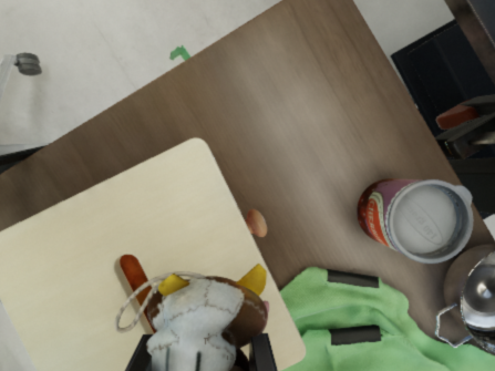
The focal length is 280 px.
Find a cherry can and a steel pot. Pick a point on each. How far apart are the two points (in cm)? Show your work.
Cherry can: pixel (380, 191), depth: about 24.7 cm
Steel pot: pixel (485, 300), depth: about 27.5 cm
Offset across the image: about 16.1 cm
Depth offset = 27.5 - 24.7 = 2.8 cm
Distance = sqrt(offset across the image^2 + depth offset^2) = sqrt(16.1^2 + 2.8^2) = 16.3 cm
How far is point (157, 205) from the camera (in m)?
0.16
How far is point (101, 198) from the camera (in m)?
0.16
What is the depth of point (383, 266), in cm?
27.6
